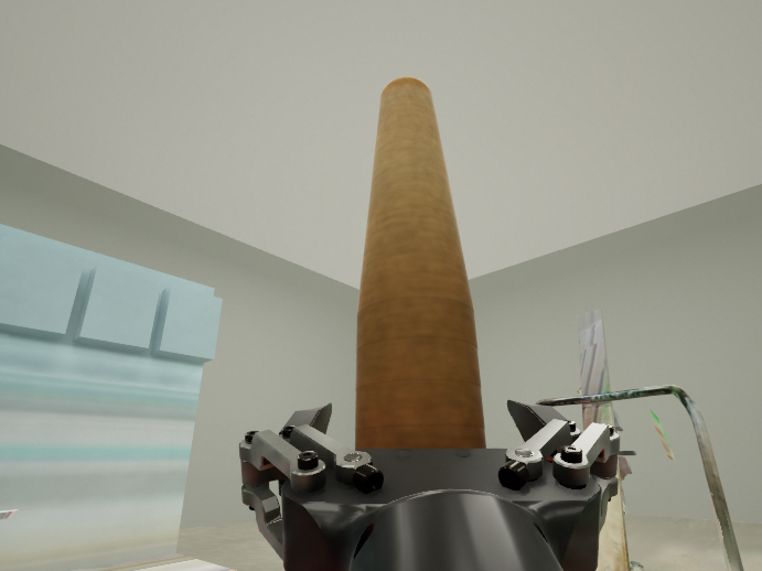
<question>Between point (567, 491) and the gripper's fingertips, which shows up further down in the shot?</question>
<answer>point (567, 491)</answer>
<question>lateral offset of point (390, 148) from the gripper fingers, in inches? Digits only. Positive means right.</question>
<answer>-0.6</answer>
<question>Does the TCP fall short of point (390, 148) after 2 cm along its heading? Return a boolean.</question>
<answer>true</answer>
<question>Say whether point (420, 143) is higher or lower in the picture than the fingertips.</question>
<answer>higher</answer>
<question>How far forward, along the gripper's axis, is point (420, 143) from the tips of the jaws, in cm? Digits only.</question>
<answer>3.3</answer>
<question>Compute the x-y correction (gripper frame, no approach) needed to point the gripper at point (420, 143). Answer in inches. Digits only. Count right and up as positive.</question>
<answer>[0.1, 6.0]</answer>
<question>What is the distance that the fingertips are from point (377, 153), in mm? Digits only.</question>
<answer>158</answer>
